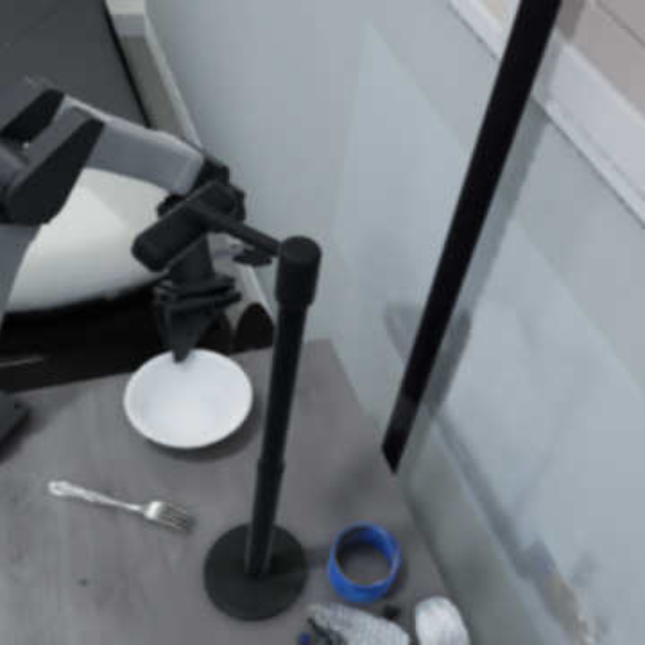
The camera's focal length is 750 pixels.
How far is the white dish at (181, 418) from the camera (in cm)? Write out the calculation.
Physical size ≈ 15.6 cm
Opposite edges: (125, 398), (252, 398)
Apparent size = 252 - 125 = 127 px
Depth = focal length * physical size / apparent size = 750 * 15.6 / 127 = 92.1 cm
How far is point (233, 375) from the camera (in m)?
1.011
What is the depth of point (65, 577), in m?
0.826
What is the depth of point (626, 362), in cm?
76.6
